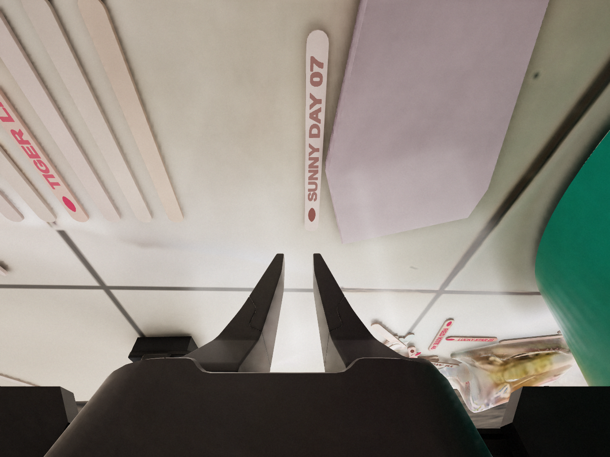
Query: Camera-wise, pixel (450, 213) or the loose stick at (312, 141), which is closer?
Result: the loose stick at (312, 141)
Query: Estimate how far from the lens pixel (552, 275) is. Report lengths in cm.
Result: 18.6 centimeters
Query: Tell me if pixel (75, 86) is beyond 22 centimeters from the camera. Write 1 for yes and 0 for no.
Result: 0
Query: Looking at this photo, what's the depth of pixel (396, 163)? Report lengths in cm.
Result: 13.5 centimeters
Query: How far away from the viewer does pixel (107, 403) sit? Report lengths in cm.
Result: 2.5 centimeters
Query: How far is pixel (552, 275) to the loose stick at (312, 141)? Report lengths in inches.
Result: 8.1 inches
